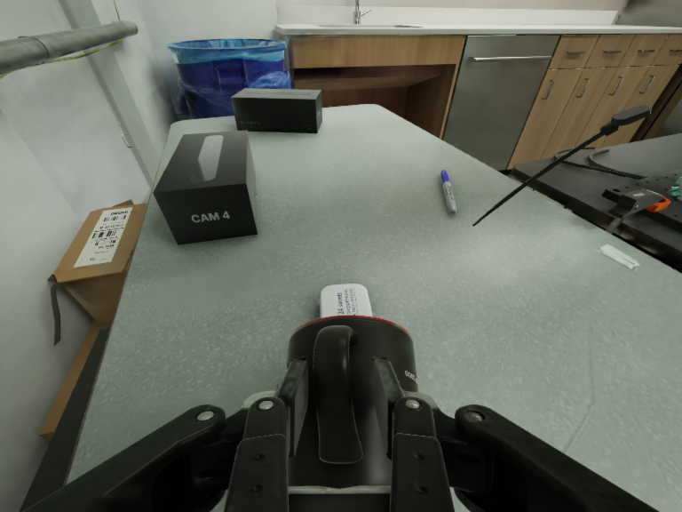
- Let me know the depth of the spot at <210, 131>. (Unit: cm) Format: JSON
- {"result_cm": 70.6}
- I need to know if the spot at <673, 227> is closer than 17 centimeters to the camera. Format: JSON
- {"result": false}
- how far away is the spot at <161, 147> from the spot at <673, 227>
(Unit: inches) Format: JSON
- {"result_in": 65.2}
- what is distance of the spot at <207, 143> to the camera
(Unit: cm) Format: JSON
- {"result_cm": 43.0}
